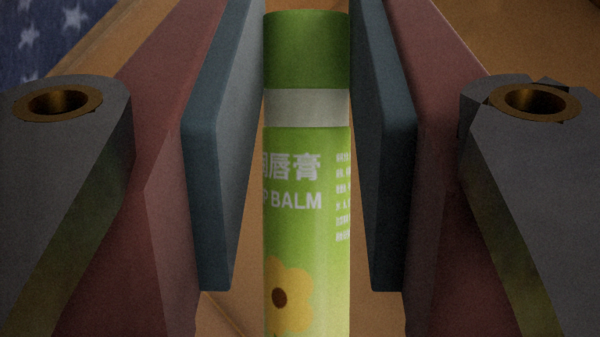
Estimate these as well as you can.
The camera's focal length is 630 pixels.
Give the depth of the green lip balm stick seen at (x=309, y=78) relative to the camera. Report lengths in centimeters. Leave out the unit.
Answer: 9.9
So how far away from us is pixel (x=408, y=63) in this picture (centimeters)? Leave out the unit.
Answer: 6.2
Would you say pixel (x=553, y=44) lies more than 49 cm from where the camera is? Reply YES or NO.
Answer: NO
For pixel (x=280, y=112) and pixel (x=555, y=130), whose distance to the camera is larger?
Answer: pixel (x=280, y=112)
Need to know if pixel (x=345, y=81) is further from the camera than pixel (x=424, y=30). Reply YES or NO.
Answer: YES
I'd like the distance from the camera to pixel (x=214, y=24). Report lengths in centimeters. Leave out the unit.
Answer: 7.4
